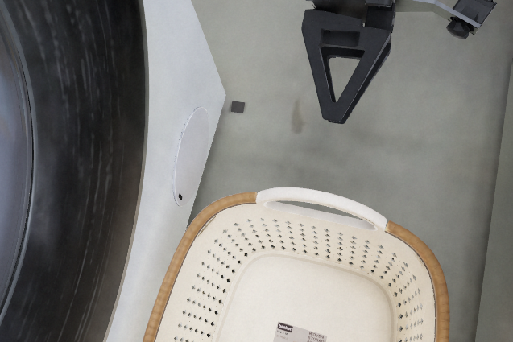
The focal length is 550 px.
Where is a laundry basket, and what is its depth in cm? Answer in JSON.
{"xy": [248, 312], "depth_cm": 61.0}
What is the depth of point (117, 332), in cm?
49.6
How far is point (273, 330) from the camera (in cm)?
59.4
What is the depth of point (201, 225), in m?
0.506
